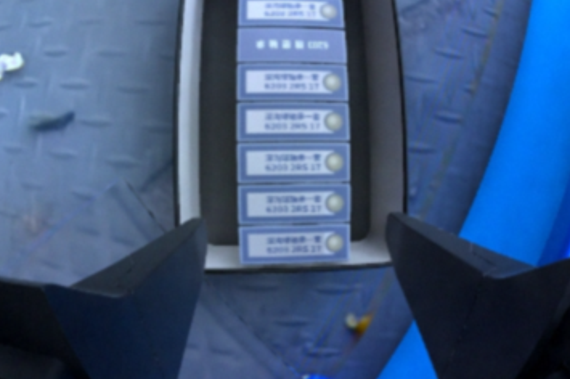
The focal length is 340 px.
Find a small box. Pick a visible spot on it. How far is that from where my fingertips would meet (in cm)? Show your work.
Where the fingertips would meet: at (297, 230), depth ≈ 11.1 cm
Small box: at (291, 195), depth ≈ 13.2 cm
Ahead = object depth − fingertip depth = 13.2 − 11.1 = 2.1 cm
Right of the fingertips ≈ -0.2 cm
Down from the fingertips ≈ -1.1 cm
Total distance = √(ahead² + right² + down²) = √(2.1² + (-0.2)² + (-1.1)²) = 2.4 cm
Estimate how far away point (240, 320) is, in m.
0.18
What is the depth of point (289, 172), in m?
0.13
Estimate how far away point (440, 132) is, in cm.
18.5
